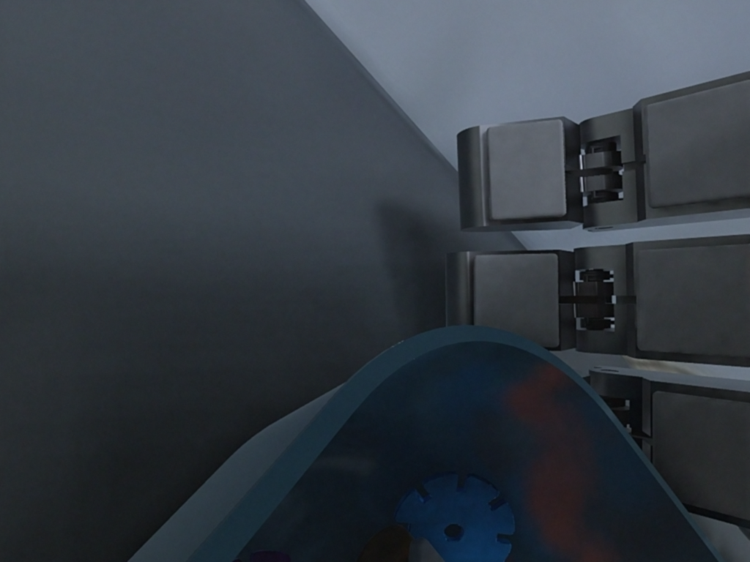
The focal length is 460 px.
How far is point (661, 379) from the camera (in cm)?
12.3
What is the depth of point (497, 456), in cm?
11.4
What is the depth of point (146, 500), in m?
0.097
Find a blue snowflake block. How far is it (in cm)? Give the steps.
Pixel: (439, 511)
Edge pixels: (394, 516), (513, 516)
Span in pixels = 513 − 394 = 119 px
Physical span ≈ 3.1 cm
Distance from the camera = focal length × physical span / span in pixels = 460 × 3.1 / 119 = 12.0 cm
